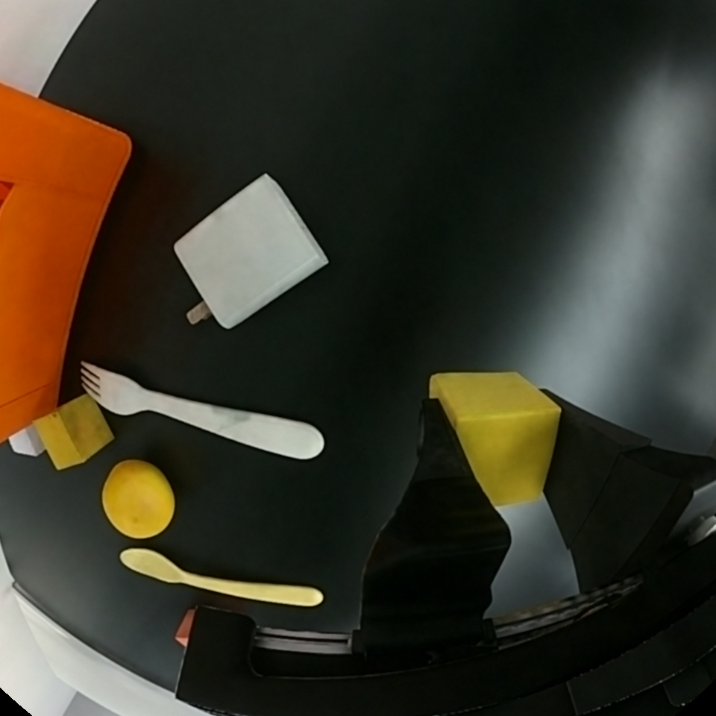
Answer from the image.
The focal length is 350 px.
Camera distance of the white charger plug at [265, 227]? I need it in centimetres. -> 12.7cm
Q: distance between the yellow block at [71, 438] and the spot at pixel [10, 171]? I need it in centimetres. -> 14.4cm
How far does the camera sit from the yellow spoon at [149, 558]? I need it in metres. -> 0.215m
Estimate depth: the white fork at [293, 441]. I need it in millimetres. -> 177mm
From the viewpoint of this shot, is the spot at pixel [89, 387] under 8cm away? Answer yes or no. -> no
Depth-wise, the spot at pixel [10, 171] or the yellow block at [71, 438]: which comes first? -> the spot at pixel [10, 171]
